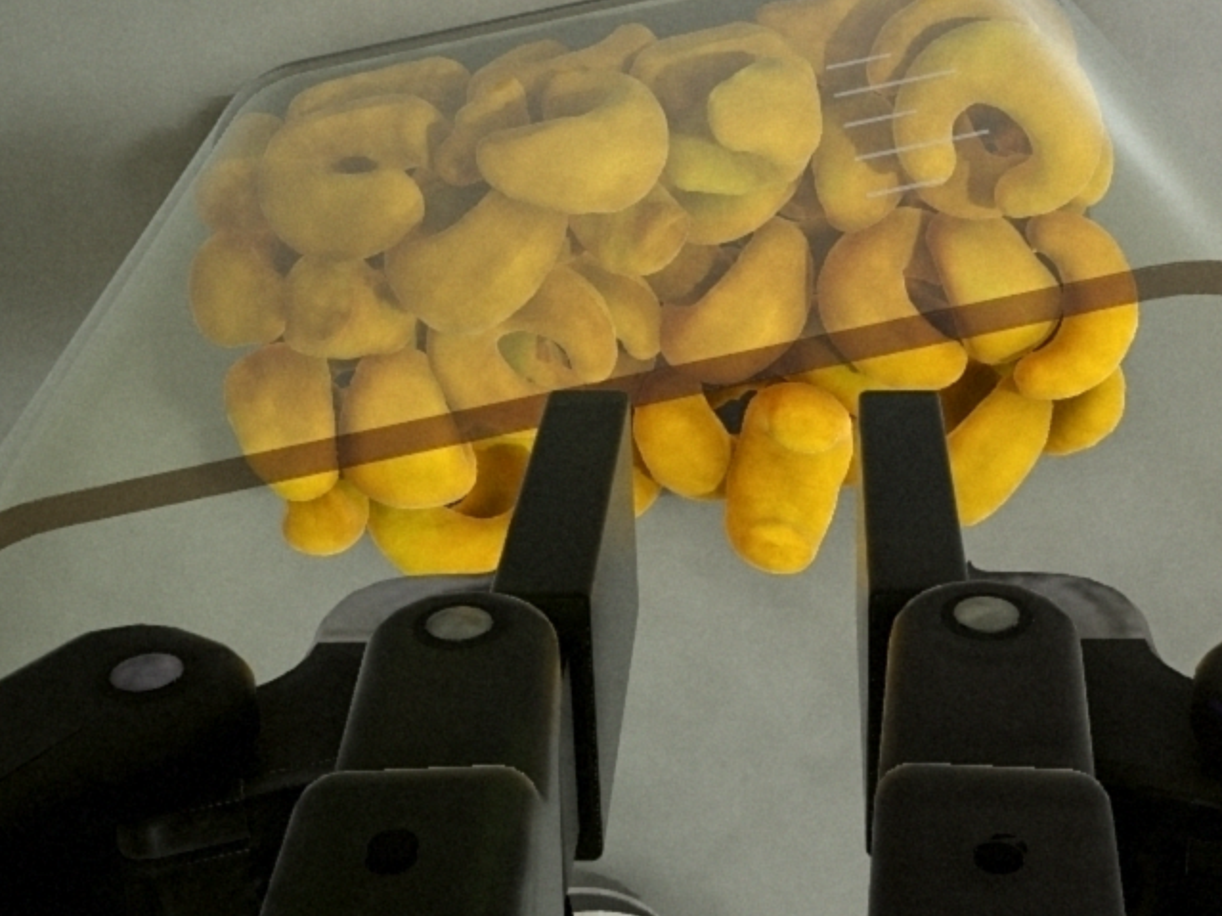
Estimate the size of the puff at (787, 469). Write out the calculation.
Physical size ≈ 3.1 cm
Endpoints: (760, 569), (812, 384)
Size in the image = √((812 - 760)² + (569 - 384)²) = 192 px
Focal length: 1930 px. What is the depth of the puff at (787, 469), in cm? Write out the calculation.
Depth = focal length · physical size / size in the image = 1930 · 3.1 / 192 = 31.2 cm
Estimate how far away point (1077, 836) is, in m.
0.093
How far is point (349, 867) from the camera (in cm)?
9.1
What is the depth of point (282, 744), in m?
0.119
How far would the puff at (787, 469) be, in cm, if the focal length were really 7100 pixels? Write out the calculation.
Depth = focal length · physical size / size in the image = 7100 · 3.1 / 192 = 114.6 cm
